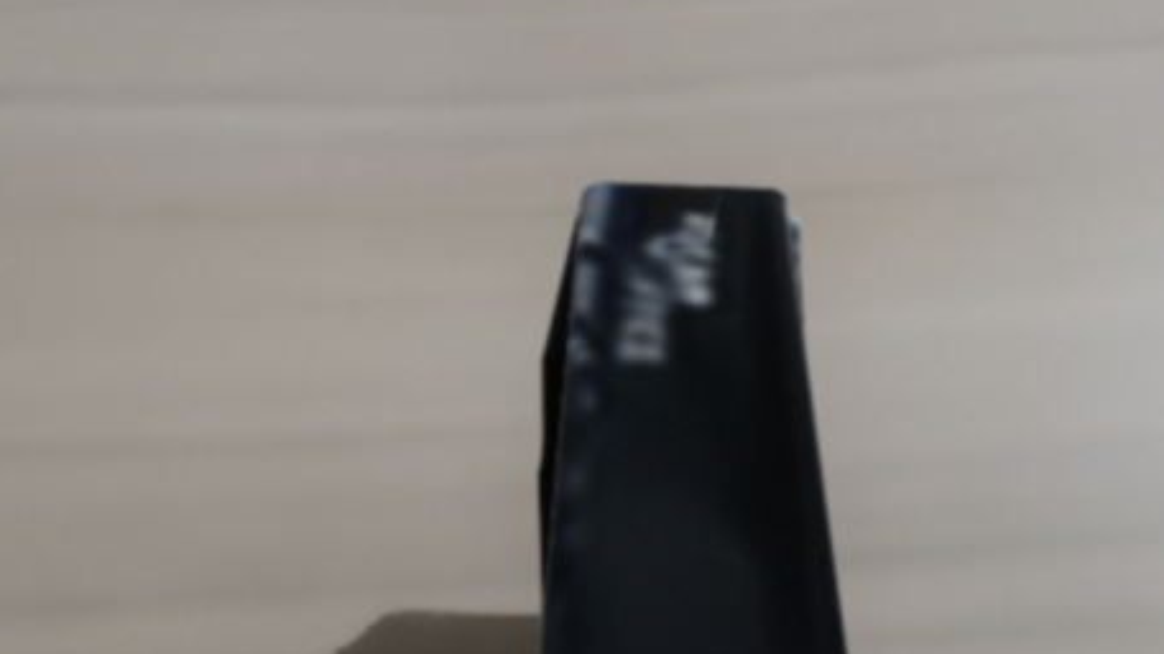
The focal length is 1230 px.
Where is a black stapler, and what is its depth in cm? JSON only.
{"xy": [687, 328], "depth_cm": 13.0}
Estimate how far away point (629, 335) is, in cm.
12.8
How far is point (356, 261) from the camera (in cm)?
23.6
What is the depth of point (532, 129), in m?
0.253
